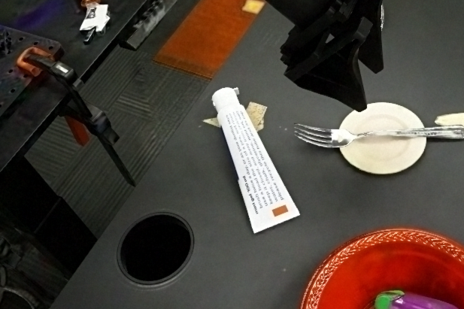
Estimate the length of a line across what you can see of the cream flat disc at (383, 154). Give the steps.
Physical size: about 8.5 cm
Endpoints: (342, 154), (421, 154)
Size in the image = 421 - 342 = 79 px
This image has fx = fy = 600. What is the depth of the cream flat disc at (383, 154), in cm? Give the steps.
Distance = focal length * physical size / size in the image = 600 * 8.5 / 79 = 64.6 cm
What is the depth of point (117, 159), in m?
0.85
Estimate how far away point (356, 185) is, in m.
0.63
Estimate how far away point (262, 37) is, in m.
0.79
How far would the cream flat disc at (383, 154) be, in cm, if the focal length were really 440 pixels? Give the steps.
Distance = focal length * physical size / size in the image = 440 * 8.5 / 79 = 47.3 cm
